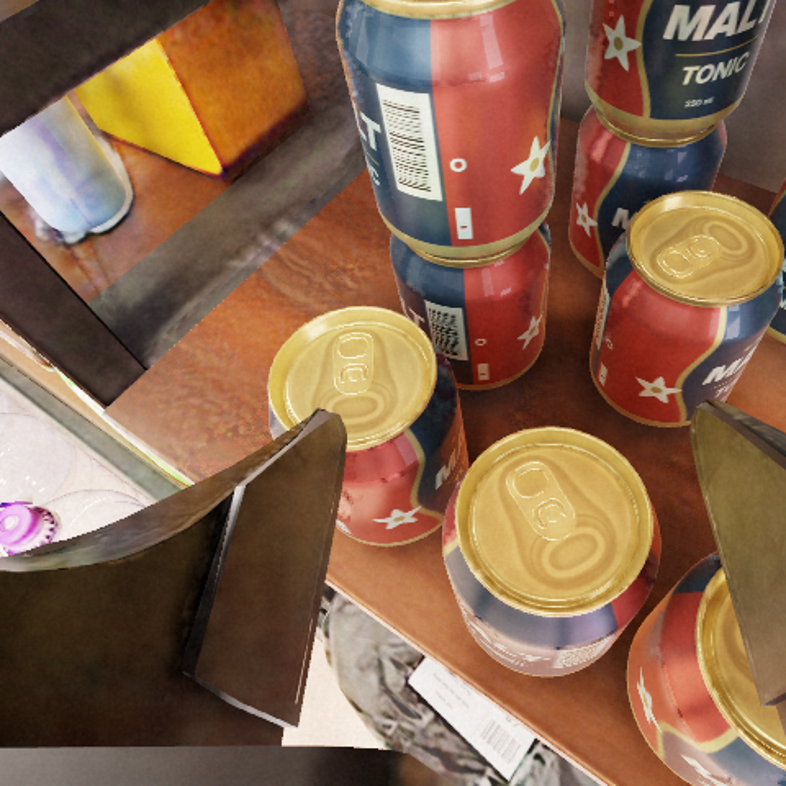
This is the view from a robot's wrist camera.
With 100 millimeters more along my pointing direction, would I still be short of the red blue can at (696,277)? Write 1 for yes and 0 for no.
=> 0
How big is the sideways gap from the hand to the red blue can at (696,277), and which way? (in mm)
=> 68 millimeters right
Which is closer to the hand's fingertips, pixel (243,431) or pixel (439,510)?
=> Pixel (439,510)
